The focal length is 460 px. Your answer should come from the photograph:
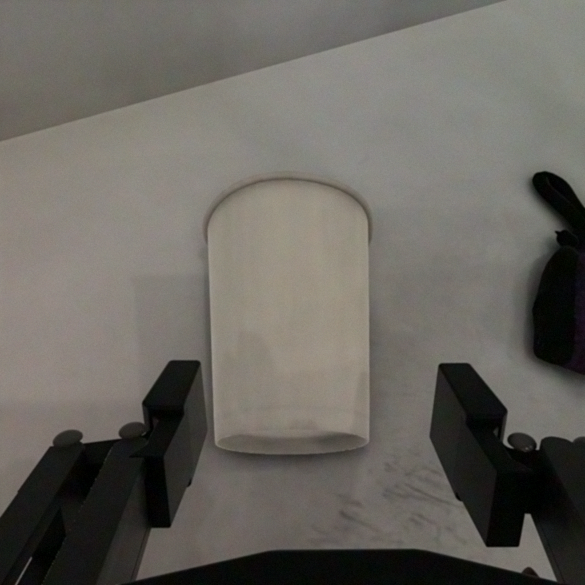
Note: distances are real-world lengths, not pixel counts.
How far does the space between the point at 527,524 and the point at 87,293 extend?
7.92 inches

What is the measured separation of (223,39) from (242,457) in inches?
10.04

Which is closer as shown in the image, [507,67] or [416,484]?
[416,484]

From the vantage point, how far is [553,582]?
0.05 m

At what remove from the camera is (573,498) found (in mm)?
64

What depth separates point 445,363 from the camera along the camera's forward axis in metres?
0.10

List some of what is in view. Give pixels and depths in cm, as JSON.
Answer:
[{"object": "paper cup", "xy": [291, 354], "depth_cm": 13.7}]

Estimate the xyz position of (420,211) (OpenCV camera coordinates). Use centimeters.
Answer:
(7.0, -4.4, 25.3)

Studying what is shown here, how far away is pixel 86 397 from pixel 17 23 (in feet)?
0.61

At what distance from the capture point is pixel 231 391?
14.0 cm

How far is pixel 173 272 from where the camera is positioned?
0.21 meters

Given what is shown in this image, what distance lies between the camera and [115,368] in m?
0.19

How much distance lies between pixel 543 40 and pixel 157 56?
298 millimetres

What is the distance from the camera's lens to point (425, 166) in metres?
0.27

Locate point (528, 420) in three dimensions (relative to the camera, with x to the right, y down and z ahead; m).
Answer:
(0.100, 0.054, 0.196)

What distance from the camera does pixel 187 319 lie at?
0.667 ft

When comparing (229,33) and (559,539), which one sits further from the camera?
(229,33)

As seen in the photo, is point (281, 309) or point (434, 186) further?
point (434, 186)
